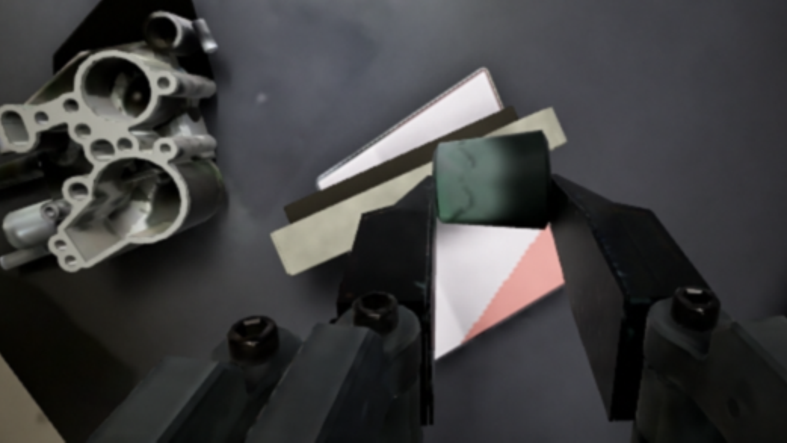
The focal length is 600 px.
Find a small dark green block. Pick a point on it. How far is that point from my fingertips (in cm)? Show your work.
Where the fingertips would meet: pixel (490, 185), depth ~ 13.5 cm
Small dark green block: pixel (467, 185), depth ~ 12.5 cm
Ahead = object depth - fingertip depth = 12.5 - 13.5 = -1.0 cm
Right of the fingertips ~ -0.6 cm
Down from the fingertips ~ 0.0 cm
Straight-line distance = sqrt(ahead**2 + right**2 + down**2) = sqrt((-1.0)**2 + (-0.6)**2 + 0.0**2) = 1.2 cm
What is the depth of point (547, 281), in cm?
24.0
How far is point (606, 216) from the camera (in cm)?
9.7
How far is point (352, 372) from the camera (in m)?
0.051
